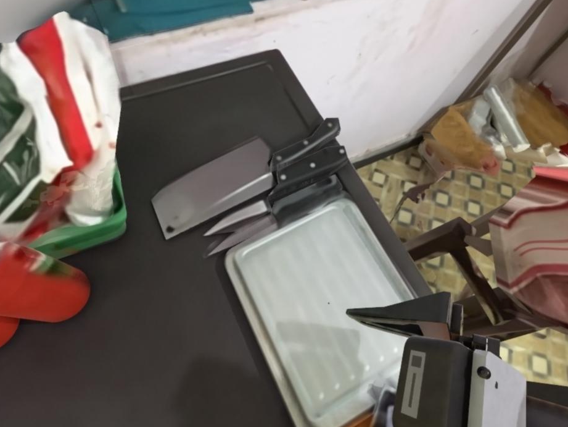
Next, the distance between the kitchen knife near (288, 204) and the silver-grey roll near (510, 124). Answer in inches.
37.8 in

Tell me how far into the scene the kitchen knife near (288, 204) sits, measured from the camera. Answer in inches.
13.9 in

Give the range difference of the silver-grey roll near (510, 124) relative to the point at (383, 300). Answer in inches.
24.2 in

